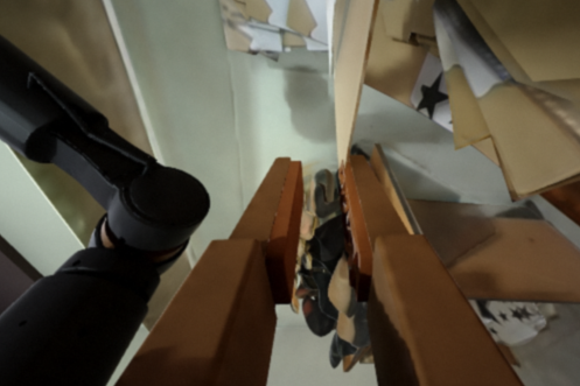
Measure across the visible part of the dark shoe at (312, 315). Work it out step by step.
Real size ≈ 13.3 cm
Opposite edges: (302, 305), (330, 332)
Apparent size = √((330 − 302)² + (332 − 305)²) = 39 px
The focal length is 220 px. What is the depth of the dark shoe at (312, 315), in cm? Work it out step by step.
Distance from the camera = focal length × real size / apparent size = 220 × 13.3 / 39 = 75.0 cm
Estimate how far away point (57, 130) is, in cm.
20.9
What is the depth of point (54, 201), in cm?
47.9
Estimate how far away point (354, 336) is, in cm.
63.1
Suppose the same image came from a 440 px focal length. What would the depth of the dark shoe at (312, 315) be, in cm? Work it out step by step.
Distance from the camera = focal length × real size / apparent size = 440 × 13.3 / 39 = 150.1 cm
